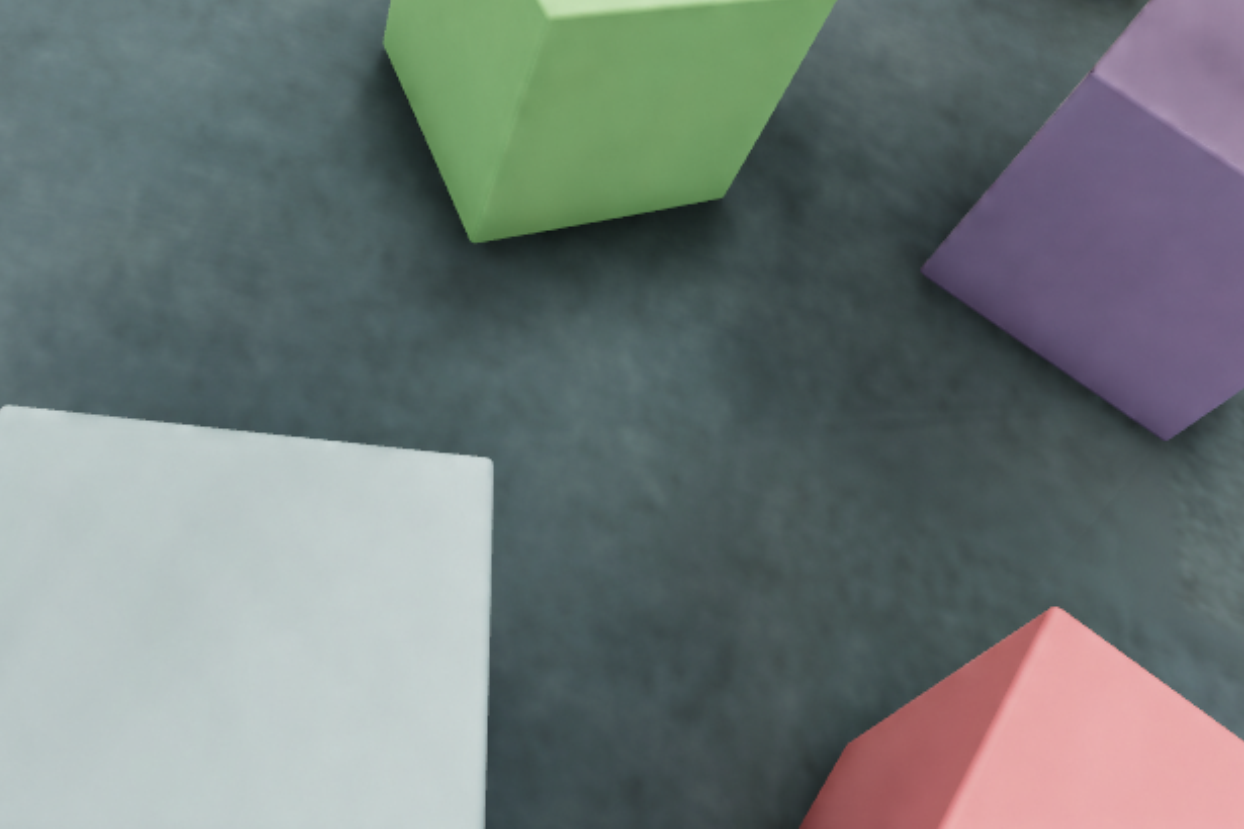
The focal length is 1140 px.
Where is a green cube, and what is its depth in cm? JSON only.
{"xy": [650, 87], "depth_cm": 24.4}
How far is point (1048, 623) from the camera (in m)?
0.163
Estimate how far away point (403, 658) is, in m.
0.141
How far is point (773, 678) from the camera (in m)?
0.224
